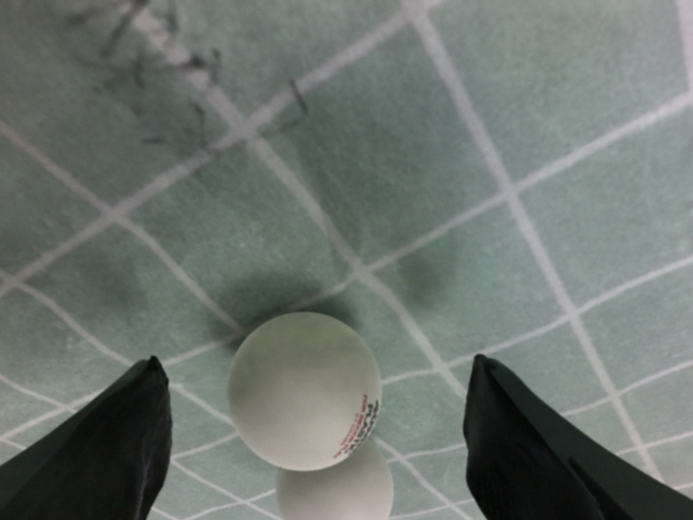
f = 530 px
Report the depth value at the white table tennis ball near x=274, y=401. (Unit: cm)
Its depth is about 11.7 centimetres.

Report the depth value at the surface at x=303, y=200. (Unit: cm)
Its depth is about 12.1 centimetres.

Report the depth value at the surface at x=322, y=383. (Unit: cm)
Its depth is about 11.8 centimetres.

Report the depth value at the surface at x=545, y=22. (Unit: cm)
Its depth is about 9.7 centimetres.

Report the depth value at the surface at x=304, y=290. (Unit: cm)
Its depth is about 13.7 centimetres.

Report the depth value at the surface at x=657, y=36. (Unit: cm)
Its depth is about 10.1 centimetres.

